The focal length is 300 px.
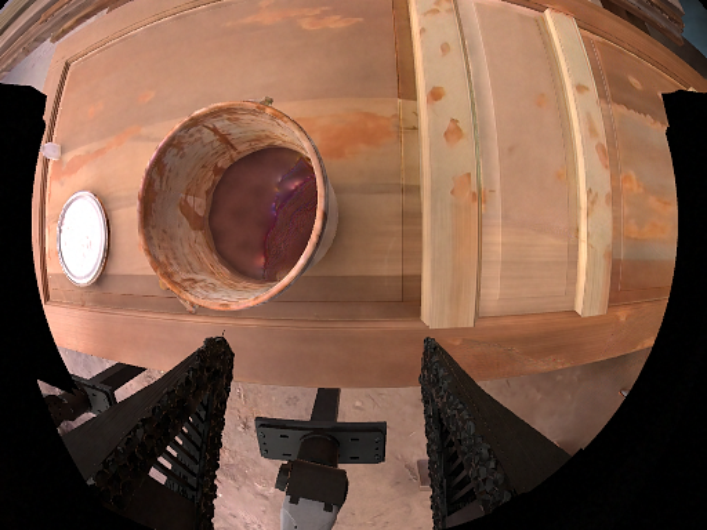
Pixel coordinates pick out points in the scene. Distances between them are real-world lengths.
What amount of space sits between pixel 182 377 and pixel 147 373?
1.731m

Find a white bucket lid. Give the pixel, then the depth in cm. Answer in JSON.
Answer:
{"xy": [90, 261], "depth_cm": 41.0}

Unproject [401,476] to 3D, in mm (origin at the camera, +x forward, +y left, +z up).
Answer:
(1335, -259, -1151)

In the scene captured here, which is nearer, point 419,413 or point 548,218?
point 548,218

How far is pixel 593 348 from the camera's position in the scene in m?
0.416

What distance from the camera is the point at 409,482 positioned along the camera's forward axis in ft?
4.391

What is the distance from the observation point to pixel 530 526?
0.035ft

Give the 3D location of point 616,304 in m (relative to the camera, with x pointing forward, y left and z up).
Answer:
(0.423, -0.512, -0.077)

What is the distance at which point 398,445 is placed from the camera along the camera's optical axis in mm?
1310

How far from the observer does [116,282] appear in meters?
0.422

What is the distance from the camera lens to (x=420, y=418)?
129.0 cm

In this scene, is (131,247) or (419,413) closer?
(131,247)

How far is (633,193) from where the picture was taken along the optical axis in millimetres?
393

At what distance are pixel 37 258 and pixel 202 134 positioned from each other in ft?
2.008

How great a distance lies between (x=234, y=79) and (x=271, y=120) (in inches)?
9.59

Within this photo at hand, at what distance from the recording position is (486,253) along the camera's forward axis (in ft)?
1.365

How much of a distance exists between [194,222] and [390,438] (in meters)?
1.387
